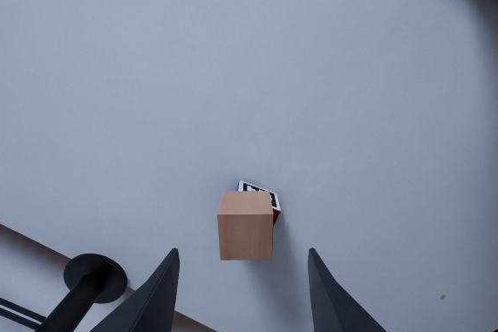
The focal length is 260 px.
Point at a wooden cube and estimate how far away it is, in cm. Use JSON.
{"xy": [248, 240], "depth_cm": 18.4}
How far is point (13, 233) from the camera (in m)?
0.396
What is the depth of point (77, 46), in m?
0.208
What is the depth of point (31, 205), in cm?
26.4
